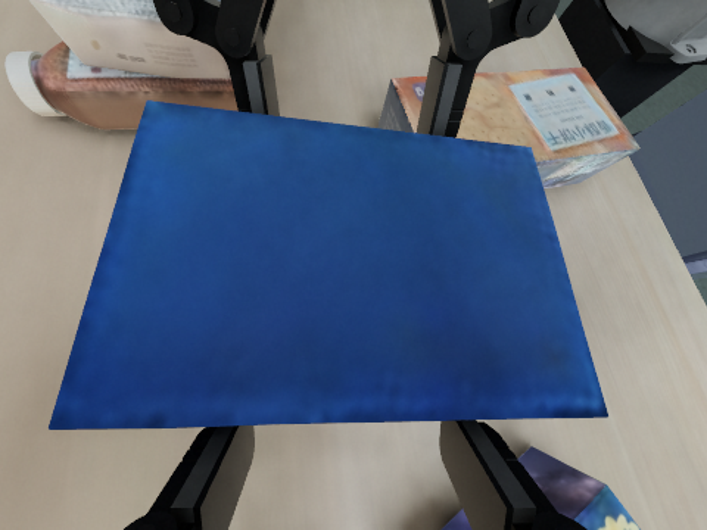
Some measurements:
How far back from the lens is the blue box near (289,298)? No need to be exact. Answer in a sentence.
The estimated depth of the blue box near (289,298) from the camera is 9 centimetres.

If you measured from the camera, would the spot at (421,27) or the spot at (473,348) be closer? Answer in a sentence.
Out of the spot at (421,27) and the spot at (473,348), closest to the camera is the spot at (473,348).

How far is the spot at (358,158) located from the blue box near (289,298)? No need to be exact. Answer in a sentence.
Measured in 3D, the distance from the spot at (358,158) to the blue box near (289,298) is 6 centimetres.

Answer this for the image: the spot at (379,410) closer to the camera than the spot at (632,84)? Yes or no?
yes

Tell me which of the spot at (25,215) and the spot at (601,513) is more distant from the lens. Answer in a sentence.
Given the spot at (25,215) and the spot at (601,513), the farther one from the lens is the spot at (25,215).

